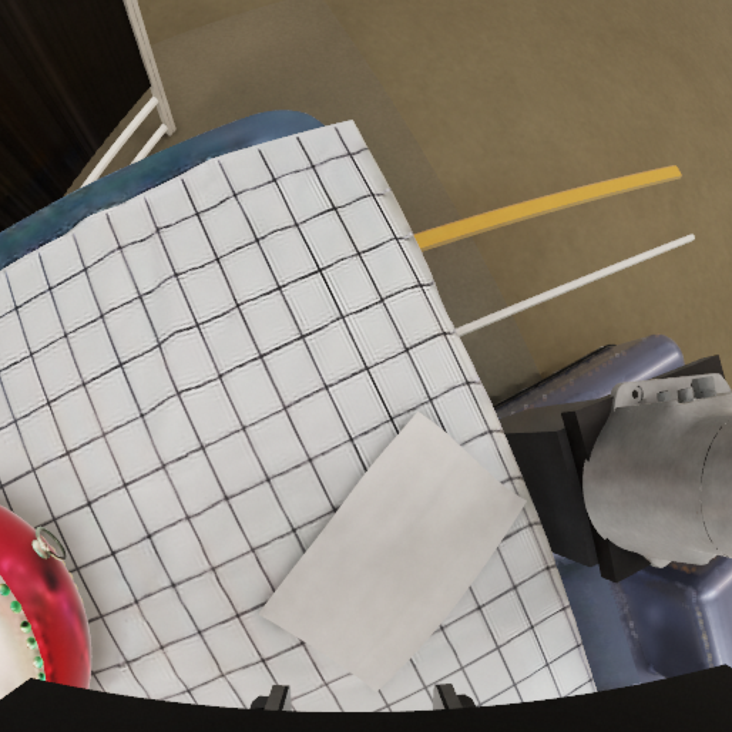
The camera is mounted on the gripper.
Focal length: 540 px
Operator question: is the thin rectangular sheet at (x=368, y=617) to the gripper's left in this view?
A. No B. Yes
A.
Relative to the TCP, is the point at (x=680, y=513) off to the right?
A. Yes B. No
A.
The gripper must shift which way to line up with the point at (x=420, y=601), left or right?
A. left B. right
B.
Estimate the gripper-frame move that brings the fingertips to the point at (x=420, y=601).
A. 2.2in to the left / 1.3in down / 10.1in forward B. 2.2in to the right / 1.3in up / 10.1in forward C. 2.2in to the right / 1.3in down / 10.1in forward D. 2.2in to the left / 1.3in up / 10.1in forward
C.
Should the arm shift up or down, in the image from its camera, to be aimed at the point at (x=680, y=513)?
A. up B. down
A.
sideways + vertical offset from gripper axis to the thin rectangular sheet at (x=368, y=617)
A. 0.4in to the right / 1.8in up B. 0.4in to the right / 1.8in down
B.
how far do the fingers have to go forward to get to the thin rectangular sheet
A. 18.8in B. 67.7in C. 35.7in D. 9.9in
D.
